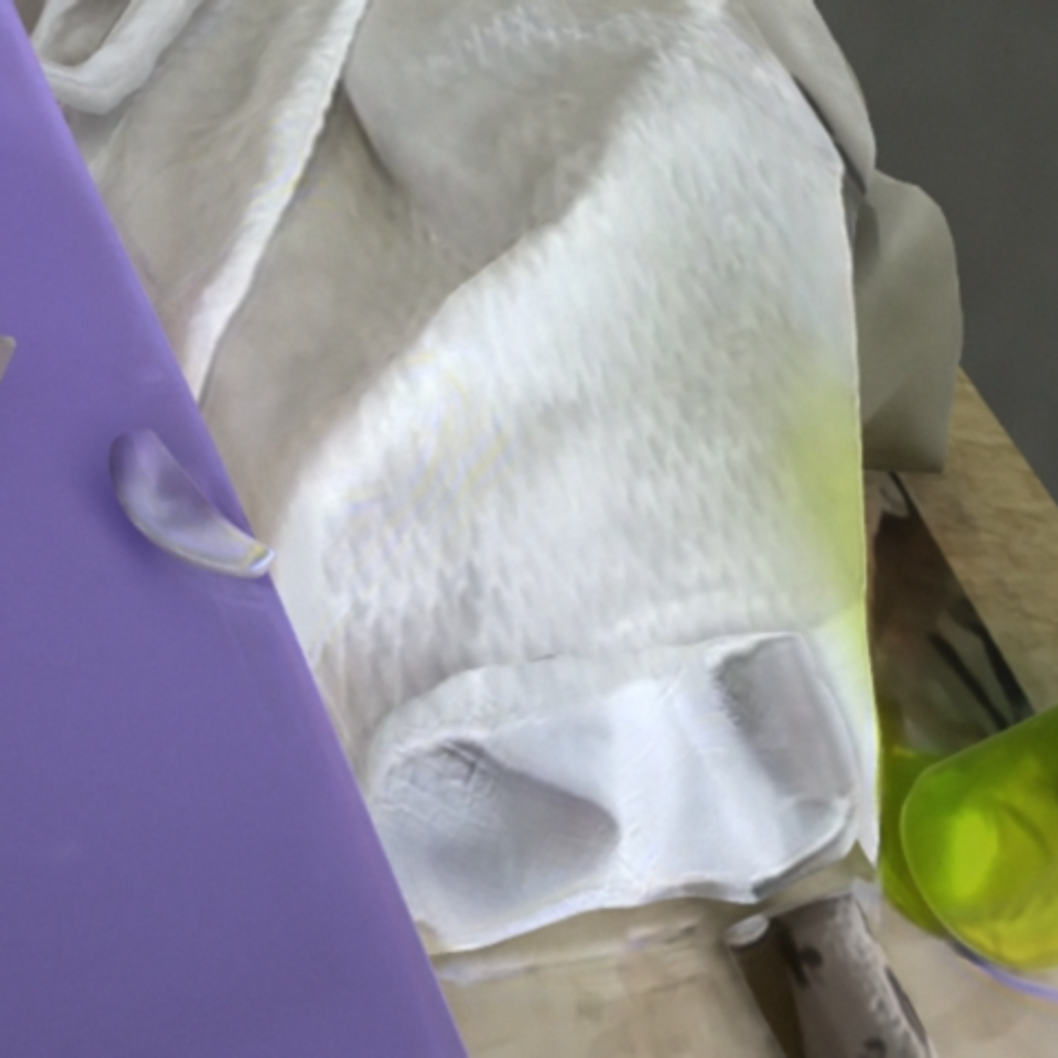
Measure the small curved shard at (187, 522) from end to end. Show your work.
Real span ~ 3.2 cm
Opposite edges: (110, 445), (242, 577)
Apparent span = sqrt((242 - 110)**2 + (577 - 445)**2) = 187 px
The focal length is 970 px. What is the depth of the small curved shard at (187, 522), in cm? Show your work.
Distance = focal length * real span / apparent span = 970 * 3.2 / 187 = 16.6 cm
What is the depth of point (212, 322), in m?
0.29
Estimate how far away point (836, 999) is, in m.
0.32
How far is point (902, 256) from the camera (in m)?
0.42
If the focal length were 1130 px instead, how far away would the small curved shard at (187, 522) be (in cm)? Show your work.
Distance = focal length * real span / apparent span = 1130 * 3.2 / 187 = 19.3 cm
